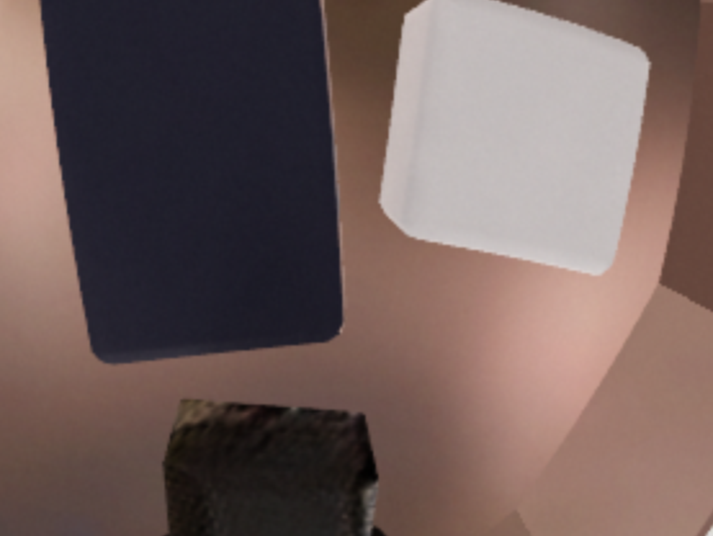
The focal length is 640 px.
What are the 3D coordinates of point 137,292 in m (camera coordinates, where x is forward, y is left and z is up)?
(0.104, 0.037, -0.004)

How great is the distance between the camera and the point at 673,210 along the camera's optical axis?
5.59 inches

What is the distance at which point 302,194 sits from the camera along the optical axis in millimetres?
104

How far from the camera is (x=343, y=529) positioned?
92mm

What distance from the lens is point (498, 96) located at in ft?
0.333

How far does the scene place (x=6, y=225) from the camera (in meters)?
0.124

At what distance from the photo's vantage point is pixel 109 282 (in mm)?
103

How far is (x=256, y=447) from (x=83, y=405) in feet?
0.213

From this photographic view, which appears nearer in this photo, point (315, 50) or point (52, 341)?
point (315, 50)

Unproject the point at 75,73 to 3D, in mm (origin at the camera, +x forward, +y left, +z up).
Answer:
(94, 44, 33)

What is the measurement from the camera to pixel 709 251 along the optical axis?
129 millimetres

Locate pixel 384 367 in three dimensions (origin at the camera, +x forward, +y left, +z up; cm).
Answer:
(14.3, -0.6, -2.2)

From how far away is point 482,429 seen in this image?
0.150 meters

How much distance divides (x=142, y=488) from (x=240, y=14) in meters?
0.110

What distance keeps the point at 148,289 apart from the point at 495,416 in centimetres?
8.8

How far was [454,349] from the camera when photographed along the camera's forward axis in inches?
5.65

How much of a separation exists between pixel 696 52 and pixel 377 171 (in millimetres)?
83

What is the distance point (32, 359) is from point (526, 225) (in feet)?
0.357

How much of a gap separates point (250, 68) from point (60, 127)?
0.033m

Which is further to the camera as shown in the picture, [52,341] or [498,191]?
[52,341]

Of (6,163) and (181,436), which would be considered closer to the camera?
(181,436)
